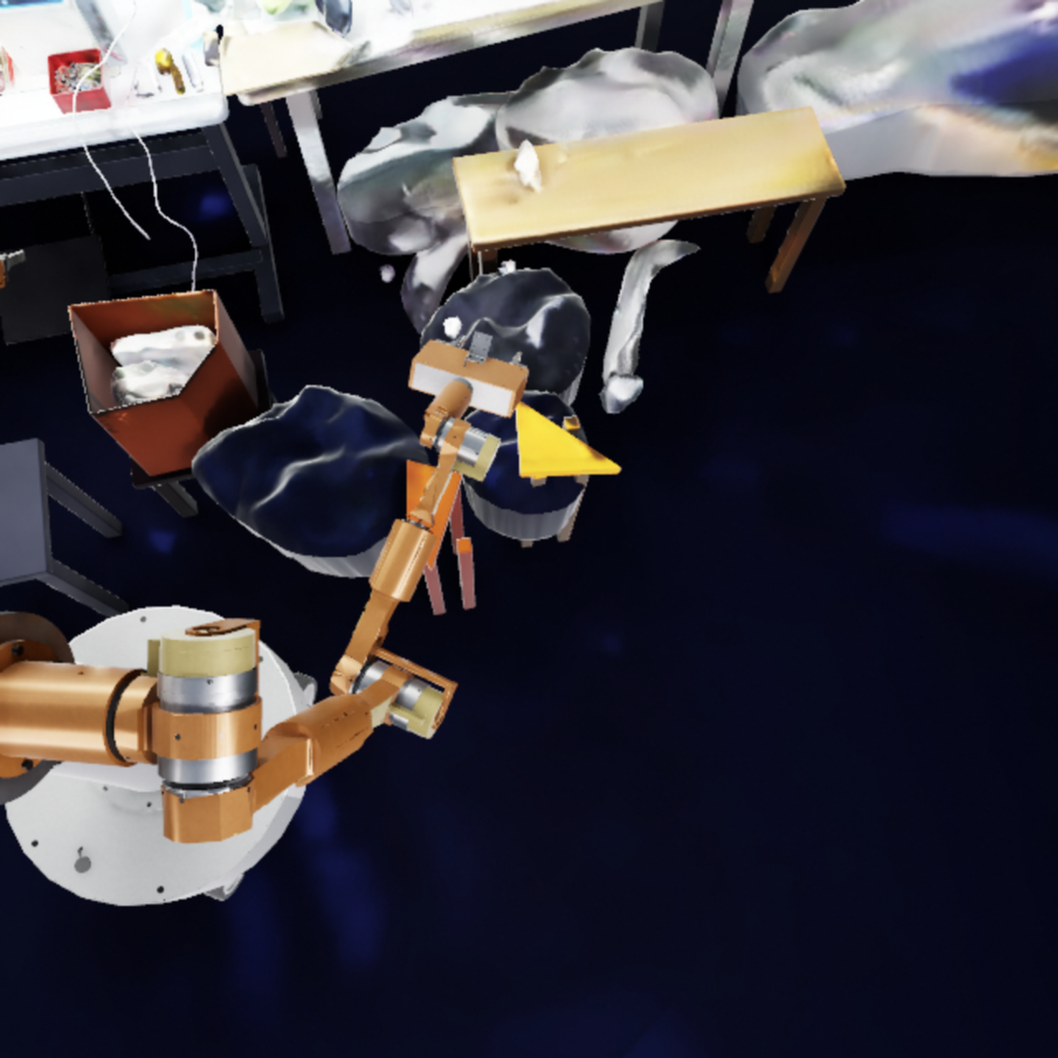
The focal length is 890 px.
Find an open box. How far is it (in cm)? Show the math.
Location: (179, 438)
Endpoints: (152, 295), (187, 467)
Span in pixels = √((187 − 152)² + (467 − 295)²) = 176 px
Real span ≈ 35.9 cm
Distance from the camera = focal length × real span / span in pixels = 890 × 35.9 / 176 = 181.5 cm
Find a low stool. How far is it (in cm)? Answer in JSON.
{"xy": [164, 481], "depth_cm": 191.9}
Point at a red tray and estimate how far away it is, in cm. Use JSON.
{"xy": [55, 60], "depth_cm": 162.4}
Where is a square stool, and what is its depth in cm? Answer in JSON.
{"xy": [22, 463], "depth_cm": 172.9}
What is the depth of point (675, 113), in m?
2.044
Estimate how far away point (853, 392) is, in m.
2.313
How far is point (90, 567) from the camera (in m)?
2.118
